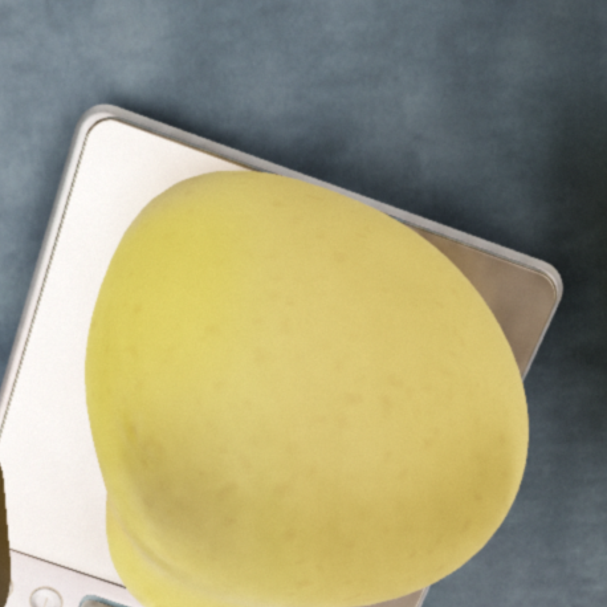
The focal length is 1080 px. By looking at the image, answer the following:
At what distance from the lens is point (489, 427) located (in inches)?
6.58

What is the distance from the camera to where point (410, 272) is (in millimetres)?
172

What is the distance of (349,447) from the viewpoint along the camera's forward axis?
0.152 m

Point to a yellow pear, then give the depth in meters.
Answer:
[237, 483], 0.151 meters

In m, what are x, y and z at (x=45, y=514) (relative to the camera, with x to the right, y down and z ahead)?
(-0.057, 0.046, 0.232)

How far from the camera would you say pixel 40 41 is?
228mm

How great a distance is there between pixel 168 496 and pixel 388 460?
0.107ft

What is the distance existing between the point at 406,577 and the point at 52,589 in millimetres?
112

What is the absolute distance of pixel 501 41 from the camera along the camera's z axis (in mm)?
229

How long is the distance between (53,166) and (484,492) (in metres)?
0.121

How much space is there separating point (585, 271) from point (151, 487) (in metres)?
0.121

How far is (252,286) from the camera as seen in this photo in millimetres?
160

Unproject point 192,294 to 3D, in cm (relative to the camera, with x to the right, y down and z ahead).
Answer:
(-1.6, -0.1, 16.0)

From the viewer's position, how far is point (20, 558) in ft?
0.793

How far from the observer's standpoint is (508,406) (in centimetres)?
17.4
